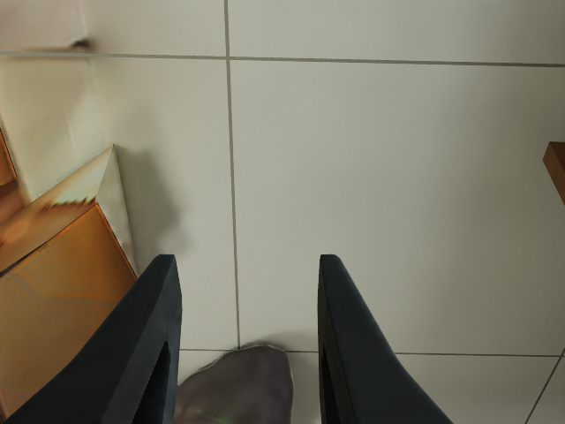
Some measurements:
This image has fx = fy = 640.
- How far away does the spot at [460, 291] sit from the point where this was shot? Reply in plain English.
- Around 1430 mm.
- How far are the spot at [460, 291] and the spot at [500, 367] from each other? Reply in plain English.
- 330 mm
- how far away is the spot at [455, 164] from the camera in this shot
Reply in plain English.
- Somewhere near 1192 mm.
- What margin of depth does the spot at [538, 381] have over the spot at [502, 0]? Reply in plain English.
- It's 686 mm farther away.
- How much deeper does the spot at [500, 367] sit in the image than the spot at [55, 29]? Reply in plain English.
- My estimate is 609 mm.
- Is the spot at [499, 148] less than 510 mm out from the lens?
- No
